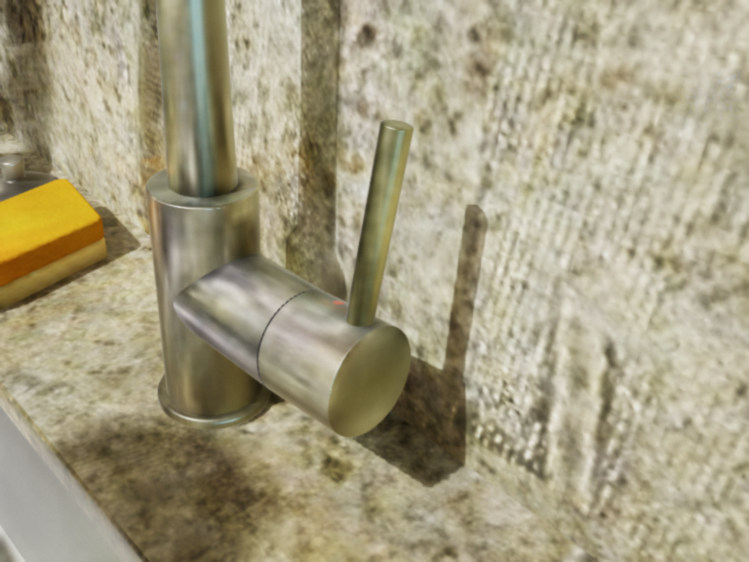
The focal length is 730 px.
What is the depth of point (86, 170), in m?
0.507
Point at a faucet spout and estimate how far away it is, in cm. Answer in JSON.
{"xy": [211, 98], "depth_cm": 26.1}
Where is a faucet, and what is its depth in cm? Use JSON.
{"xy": [195, 243], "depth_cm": 27.8}
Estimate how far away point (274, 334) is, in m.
0.259
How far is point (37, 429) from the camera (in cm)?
31.7
